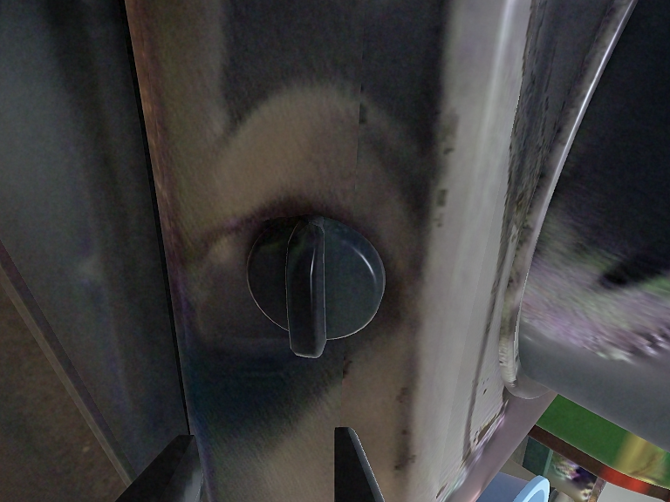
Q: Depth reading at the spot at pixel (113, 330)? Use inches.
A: 7.5
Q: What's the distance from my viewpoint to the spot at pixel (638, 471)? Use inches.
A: 19.5
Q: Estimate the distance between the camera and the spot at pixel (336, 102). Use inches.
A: 4.8
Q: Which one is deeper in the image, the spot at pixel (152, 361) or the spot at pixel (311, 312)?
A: spot at pixel (152, 361)
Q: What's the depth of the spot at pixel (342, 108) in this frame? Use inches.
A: 4.8
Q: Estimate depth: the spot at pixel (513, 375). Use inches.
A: 8.5
